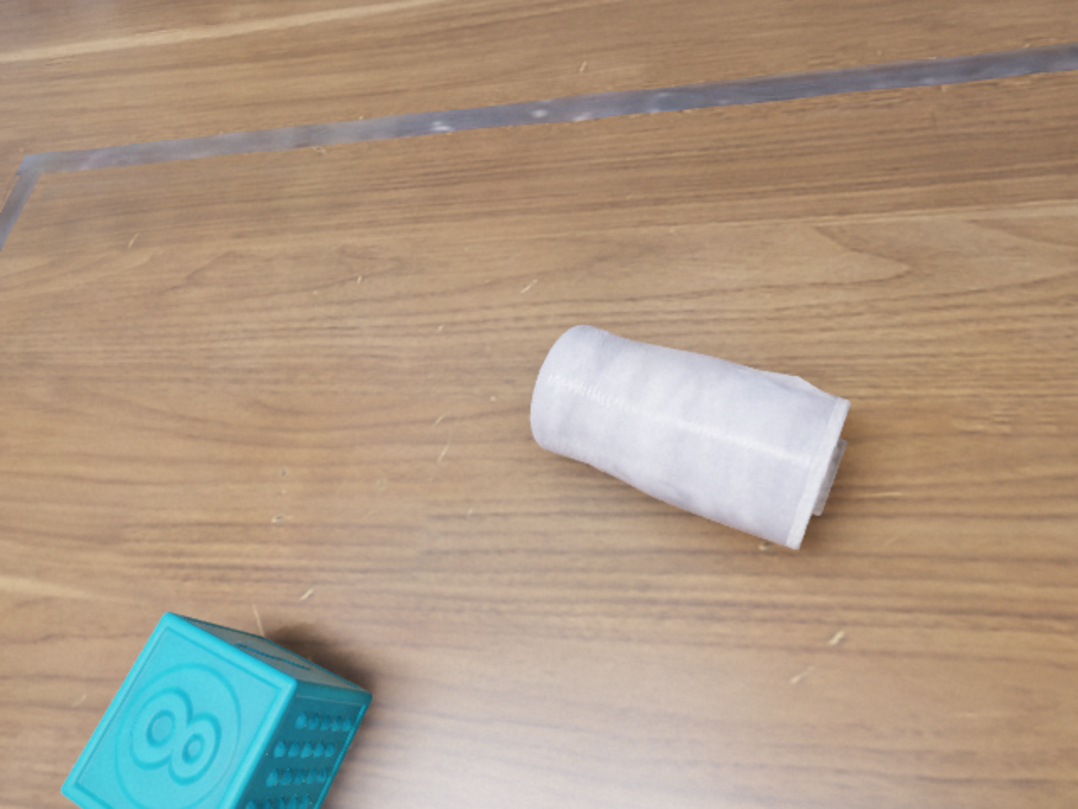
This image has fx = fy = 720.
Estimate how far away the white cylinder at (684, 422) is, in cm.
22.2
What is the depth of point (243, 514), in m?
0.30
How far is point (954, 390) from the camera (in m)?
0.26
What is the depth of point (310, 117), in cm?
39.8
